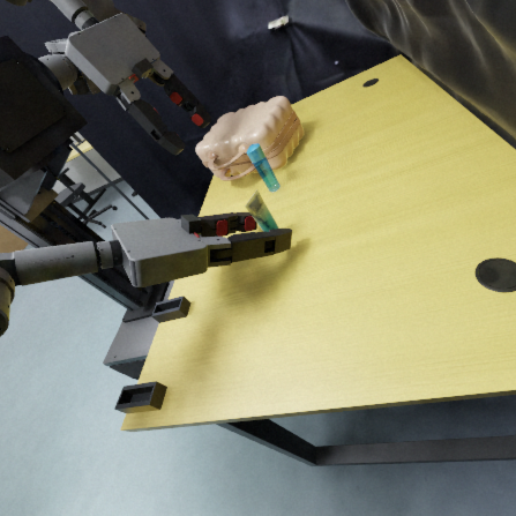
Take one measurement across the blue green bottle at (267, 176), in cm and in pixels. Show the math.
Physical span ≈ 9.9 cm
Opposite edges: (259, 160), (275, 191)
Apparent span = √((275 - 259)² + (191 - 160)²) = 35 px
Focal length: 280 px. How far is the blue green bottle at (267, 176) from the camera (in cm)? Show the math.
Depth = focal length · physical span / apparent span = 280 · 9.9 / 35 = 79.2 cm
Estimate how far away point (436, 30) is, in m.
0.511
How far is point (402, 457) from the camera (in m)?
0.847
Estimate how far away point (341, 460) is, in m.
0.905
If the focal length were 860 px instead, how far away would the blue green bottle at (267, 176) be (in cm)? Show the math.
Depth = focal length · physical span / apparent span = 860 · 9.9 / 35 = 243.3 cm
